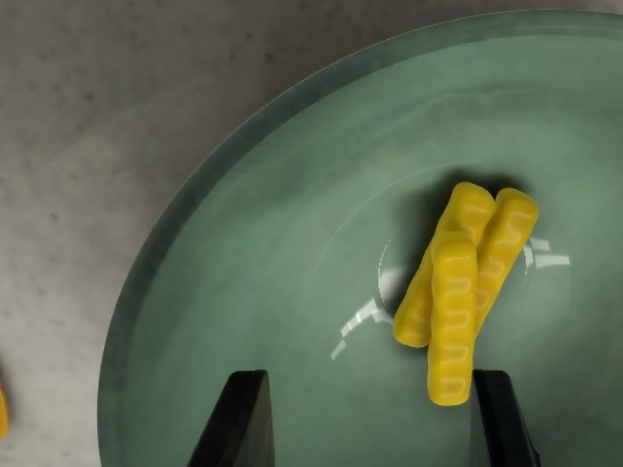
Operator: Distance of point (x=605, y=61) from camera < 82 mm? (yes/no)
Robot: no
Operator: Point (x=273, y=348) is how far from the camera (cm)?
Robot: approx. 20.5 cm
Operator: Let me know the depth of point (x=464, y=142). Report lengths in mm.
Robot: approx. 195 mm
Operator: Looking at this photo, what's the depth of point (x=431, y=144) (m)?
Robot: approx. 0.195 m
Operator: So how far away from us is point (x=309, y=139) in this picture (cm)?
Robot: approx. 16.5 cm
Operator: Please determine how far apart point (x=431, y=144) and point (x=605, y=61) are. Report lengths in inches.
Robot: approx. 2.6 in
